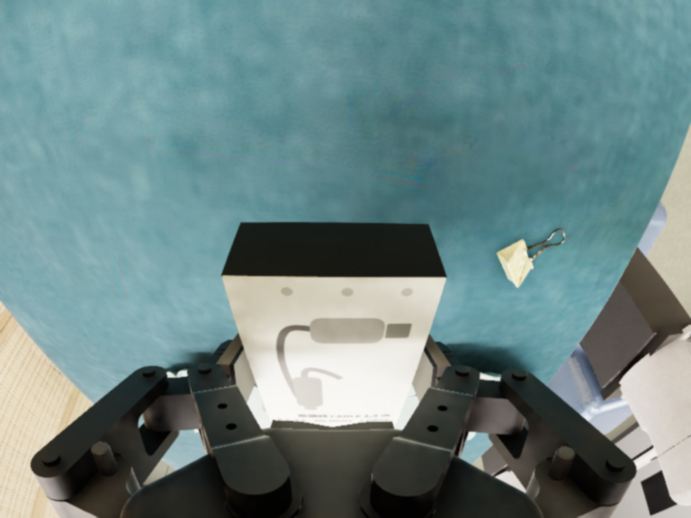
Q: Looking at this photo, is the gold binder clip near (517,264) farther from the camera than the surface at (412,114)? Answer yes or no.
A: Yes.
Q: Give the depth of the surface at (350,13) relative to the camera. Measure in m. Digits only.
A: 0.140
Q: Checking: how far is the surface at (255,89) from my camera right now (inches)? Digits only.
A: 6.5
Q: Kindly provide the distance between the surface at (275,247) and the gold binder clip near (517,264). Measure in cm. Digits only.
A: 19.5
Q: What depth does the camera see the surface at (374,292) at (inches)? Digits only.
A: 4.1
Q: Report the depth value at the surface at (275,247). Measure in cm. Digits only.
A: 10.8
